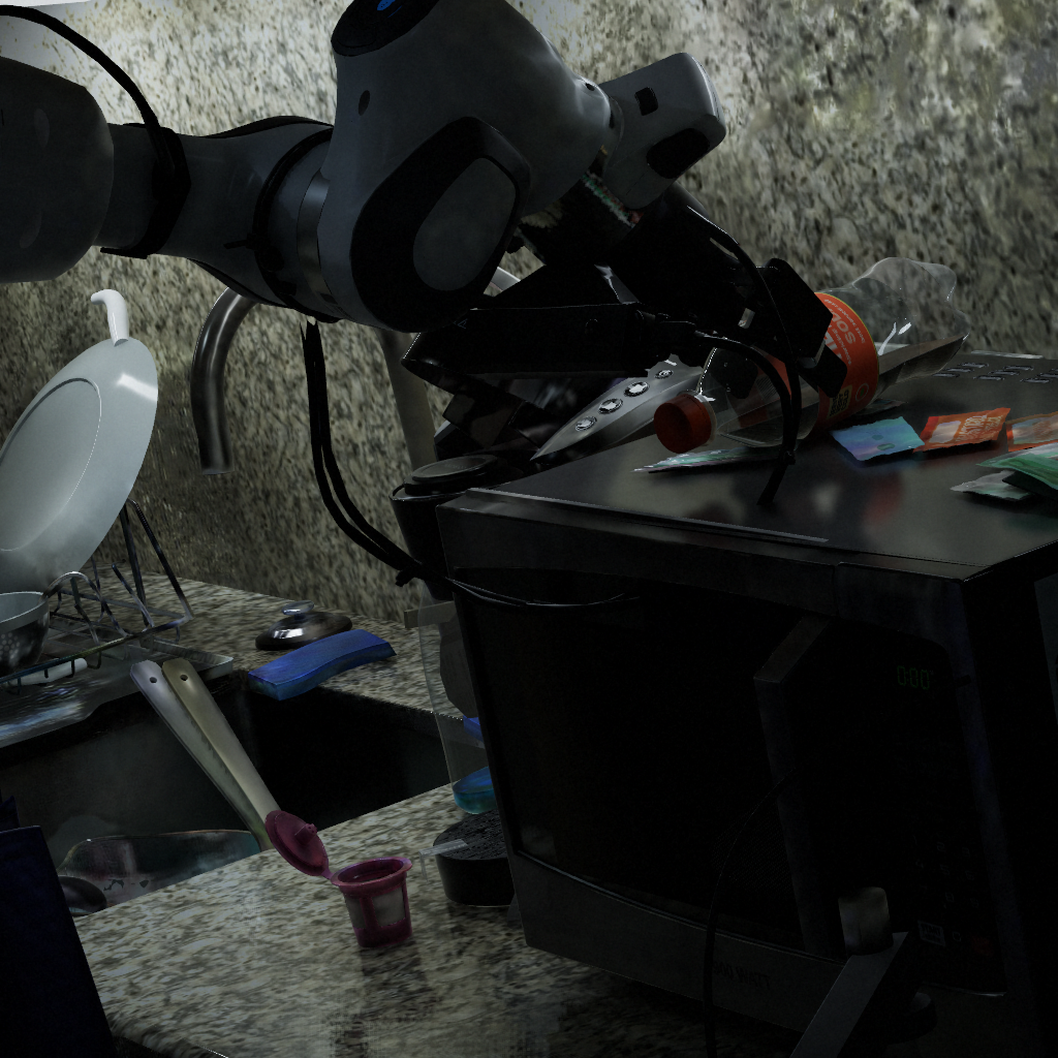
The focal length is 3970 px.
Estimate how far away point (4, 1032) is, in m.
2.174
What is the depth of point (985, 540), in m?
1.875
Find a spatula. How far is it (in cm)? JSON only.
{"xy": [160, 694], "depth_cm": 295.1}
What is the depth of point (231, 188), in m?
2.044
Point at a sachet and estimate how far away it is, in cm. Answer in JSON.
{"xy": [693, 458], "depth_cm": 218.5}
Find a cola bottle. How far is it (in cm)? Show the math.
Pixel: (903, 324)
Edge pixels: (841, 287), (891, 386)
Apparent size = sqrt((891 - 841)^2 + (386 - 287)^2) = 111 px
True size ≈ 6.2 cm
Distance from the camera = focal length * true size / apparent size = 3970 * 6.2 / 111 = 221.7 cm
